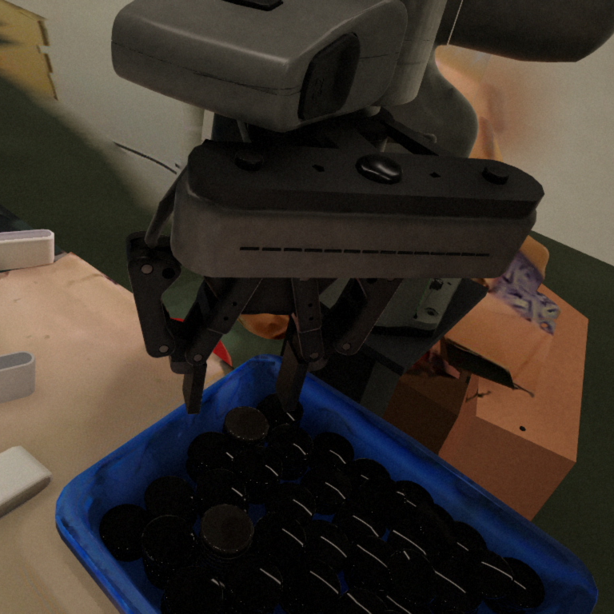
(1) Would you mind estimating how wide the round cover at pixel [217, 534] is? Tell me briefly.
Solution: 1.4 in, roughly.
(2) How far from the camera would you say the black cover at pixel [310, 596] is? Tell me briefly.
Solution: 14.8 in, roughly.
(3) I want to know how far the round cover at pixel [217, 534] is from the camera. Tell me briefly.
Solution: Approximately 15.4 in.
